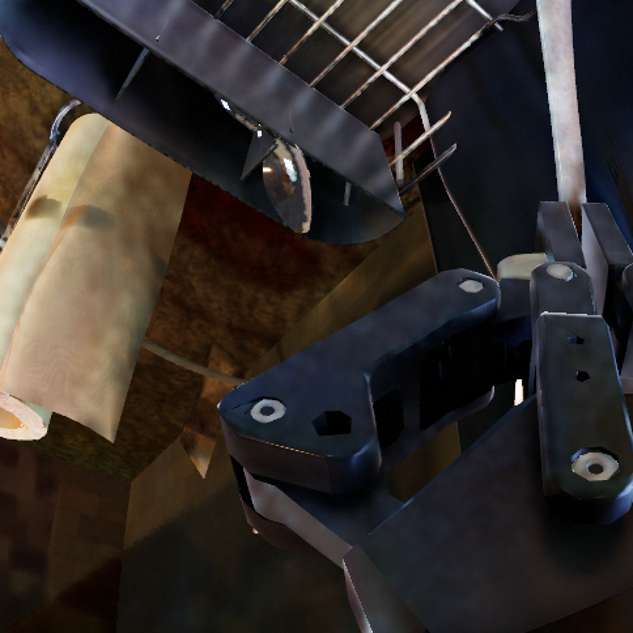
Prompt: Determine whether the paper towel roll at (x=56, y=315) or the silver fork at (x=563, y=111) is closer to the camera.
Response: The silver fork.

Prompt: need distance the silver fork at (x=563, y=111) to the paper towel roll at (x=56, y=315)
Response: 358 mm.

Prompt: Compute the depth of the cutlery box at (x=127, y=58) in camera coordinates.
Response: 386 mm.

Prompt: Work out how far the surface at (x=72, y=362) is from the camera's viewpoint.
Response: 406 mm.

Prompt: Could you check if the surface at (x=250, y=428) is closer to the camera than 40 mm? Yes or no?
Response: No.

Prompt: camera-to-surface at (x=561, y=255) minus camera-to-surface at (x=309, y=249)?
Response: -551 mm.

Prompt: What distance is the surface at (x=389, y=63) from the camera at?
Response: 433 mm.

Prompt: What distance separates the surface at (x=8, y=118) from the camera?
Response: 553 mm.

